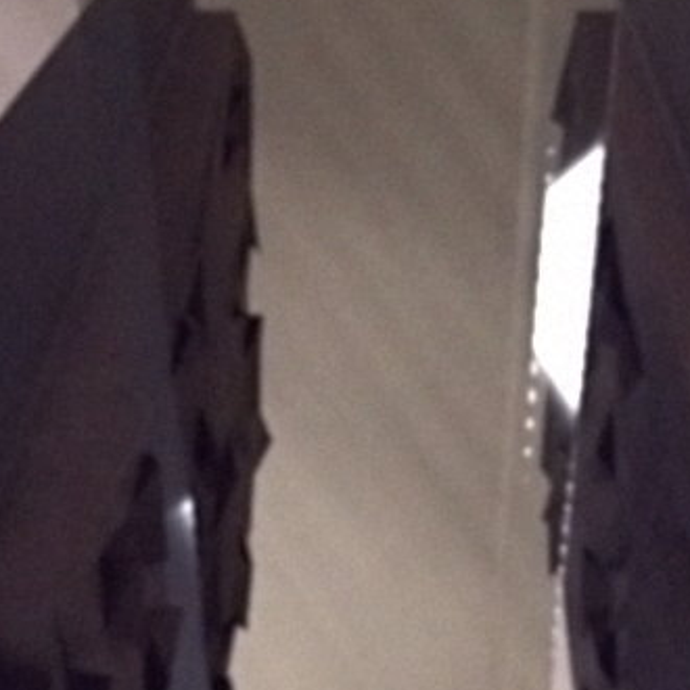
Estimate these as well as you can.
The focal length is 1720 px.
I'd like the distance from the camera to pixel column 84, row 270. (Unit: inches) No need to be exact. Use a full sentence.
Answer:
The estimated depth of pixel column 84, row 270 from the camera is 2 inches.
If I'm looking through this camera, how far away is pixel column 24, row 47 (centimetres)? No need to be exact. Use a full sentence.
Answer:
From where the picture was taken, pixel column 24, row 47 is about 17 centimetres away.
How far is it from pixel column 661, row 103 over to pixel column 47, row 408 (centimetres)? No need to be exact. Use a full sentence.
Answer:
Going straight from pixel column 661, row 103 to pixel column 47, row 408 covers 3 centimetres.
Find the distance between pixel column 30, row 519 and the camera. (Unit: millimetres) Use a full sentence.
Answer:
In camera coordinates, pixel column 30, row 519 has a depth of 40 millimetres.
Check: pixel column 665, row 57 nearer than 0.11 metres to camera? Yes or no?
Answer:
yes
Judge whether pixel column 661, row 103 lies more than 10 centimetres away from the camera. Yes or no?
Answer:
no
